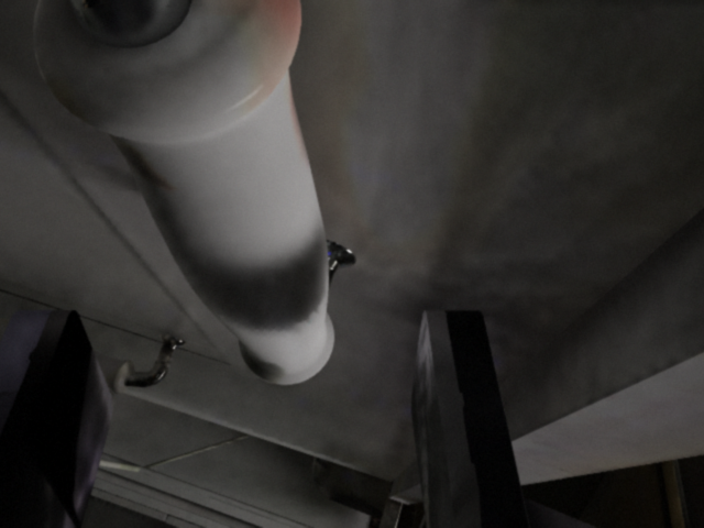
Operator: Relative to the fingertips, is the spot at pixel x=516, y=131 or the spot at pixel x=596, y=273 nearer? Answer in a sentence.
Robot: The spot at pixel x=516, y=131 — that one's closer.
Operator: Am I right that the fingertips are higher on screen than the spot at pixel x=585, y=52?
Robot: No.
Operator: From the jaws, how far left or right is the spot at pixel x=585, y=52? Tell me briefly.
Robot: 38mm to the right.
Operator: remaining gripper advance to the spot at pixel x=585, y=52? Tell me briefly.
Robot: Roughly 9mm ahead of the tips.
